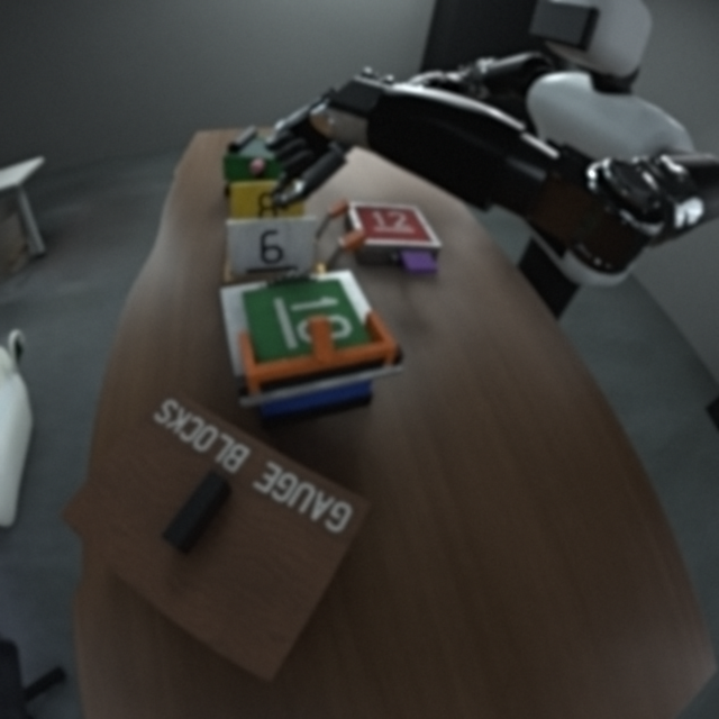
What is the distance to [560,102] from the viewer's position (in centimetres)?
46.1

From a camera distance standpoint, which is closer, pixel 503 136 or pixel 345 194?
pixel 503 136

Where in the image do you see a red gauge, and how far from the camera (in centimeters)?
(392,225), 60.6 centimeters

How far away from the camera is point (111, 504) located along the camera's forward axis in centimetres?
20.6

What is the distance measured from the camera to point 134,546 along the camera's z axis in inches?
7.57

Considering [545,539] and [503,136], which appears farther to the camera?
[545,539]

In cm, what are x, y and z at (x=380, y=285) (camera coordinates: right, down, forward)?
(3.2, -11.2, 56.0)

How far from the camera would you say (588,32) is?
280mm

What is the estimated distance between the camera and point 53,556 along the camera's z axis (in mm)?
756

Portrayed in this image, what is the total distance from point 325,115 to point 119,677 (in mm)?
547

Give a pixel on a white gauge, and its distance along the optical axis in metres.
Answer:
[279, 248], 0.460 metres

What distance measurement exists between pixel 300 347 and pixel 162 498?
0.18 metres

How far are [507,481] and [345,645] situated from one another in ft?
0.80

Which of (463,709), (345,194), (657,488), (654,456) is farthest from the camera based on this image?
(654,456)

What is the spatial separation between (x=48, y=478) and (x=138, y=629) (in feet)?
3.64

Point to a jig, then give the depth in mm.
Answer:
(413, 255), 516 mm

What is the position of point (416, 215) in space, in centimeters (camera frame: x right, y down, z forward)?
(10.4, -26.6, 64.5)

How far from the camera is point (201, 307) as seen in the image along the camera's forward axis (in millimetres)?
478

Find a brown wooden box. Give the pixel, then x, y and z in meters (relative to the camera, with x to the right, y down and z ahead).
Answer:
(254, 516), at (-0.069, 0.103, 0.224)

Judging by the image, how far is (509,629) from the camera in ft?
0.89

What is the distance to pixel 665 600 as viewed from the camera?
28.2 cm
